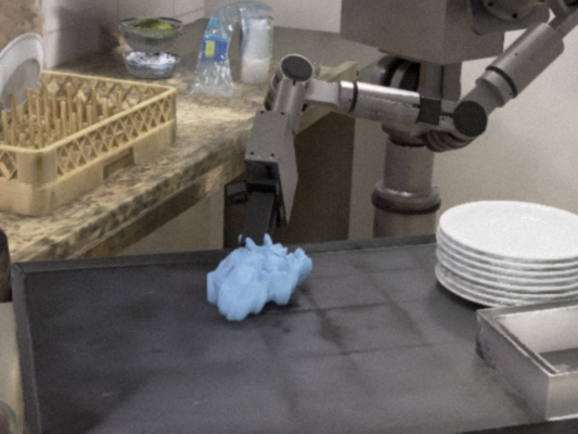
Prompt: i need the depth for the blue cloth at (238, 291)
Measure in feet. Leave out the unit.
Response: 4.2

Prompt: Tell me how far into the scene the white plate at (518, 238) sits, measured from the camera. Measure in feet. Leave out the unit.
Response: 4.5

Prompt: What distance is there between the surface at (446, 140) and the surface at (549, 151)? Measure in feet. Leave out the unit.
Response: 5.3

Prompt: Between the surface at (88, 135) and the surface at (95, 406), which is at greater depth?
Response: surface at (88, 135)

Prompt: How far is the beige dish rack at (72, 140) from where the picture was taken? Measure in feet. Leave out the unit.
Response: 5.7

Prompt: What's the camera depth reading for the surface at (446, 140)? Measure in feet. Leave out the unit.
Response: 5.4

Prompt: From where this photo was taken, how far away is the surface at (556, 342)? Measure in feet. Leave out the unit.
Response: 4.1

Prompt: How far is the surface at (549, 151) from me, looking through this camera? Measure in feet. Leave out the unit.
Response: 10.4

